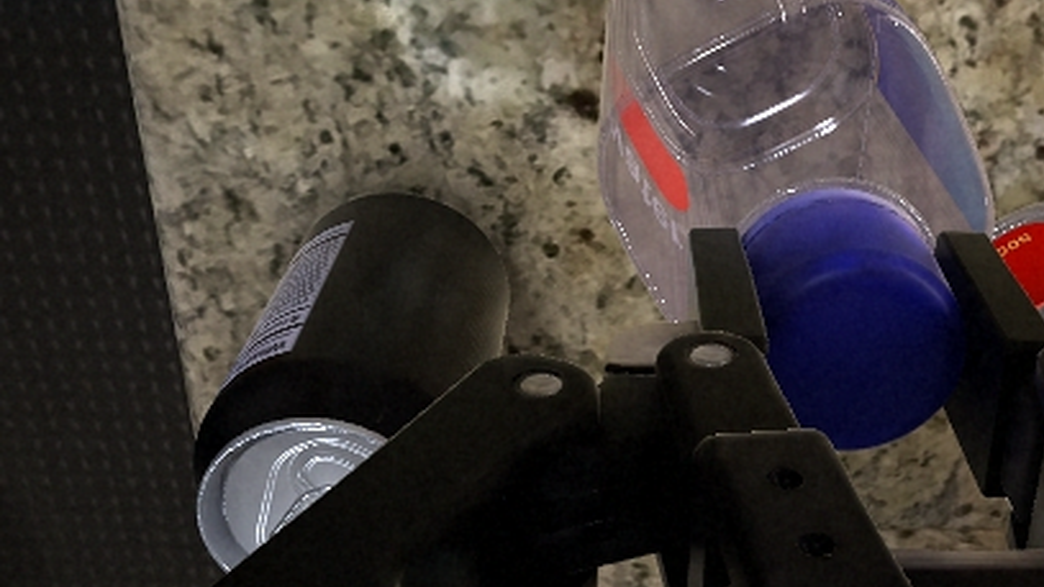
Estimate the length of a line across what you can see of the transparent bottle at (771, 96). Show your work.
Real span ~ 5.6 cm
Edge pixels: (597, 143), (934, 53)
Span in the image = sqrt((934 - 597)**2 + (143 - 53)**2) = 349 px
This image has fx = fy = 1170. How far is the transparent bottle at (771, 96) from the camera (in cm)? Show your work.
Distance from the camera = focal length * real span / span in the image = 1170 * 5.6 / 349 = 18.8 cm
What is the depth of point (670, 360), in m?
0.125
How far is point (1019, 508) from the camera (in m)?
0.136
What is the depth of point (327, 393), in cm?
25.8
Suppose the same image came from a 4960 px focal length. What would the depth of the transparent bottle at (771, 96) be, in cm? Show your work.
Distance from the camera = focal length * real span / span in the image = 4960 * 5.6 / 349 = 79.6 cm
